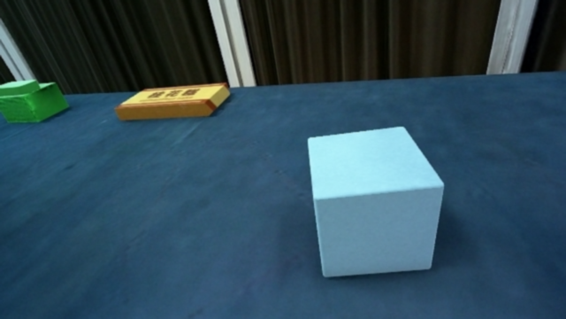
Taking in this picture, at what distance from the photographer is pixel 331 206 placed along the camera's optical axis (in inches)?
4.78

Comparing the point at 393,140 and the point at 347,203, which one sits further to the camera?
the point at 393,140

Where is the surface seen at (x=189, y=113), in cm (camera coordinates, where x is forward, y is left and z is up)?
(34.4, 10.6, 5.2)

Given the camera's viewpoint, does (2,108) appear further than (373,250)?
Yes

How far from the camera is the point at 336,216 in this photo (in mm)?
124

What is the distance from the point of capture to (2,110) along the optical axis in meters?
0.422

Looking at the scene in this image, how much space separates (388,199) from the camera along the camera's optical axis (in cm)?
11.9

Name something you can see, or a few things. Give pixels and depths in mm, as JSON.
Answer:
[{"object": "light blue cube", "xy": [377, 178], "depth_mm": 123}, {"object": "green block", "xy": [12, 103], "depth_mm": 408}]

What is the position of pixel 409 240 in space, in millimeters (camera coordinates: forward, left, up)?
(131, -54, -35)

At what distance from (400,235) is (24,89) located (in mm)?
491

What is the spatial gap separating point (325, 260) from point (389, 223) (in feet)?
0.110

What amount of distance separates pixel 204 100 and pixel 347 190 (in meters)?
0.257

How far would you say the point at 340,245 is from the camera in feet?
0.437

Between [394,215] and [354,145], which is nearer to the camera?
[394,215]

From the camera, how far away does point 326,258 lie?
5.43 inches

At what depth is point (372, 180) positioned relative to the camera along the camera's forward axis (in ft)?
0.403

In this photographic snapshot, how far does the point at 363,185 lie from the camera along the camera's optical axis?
0.121 meters

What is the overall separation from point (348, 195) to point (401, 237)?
0.034 meters
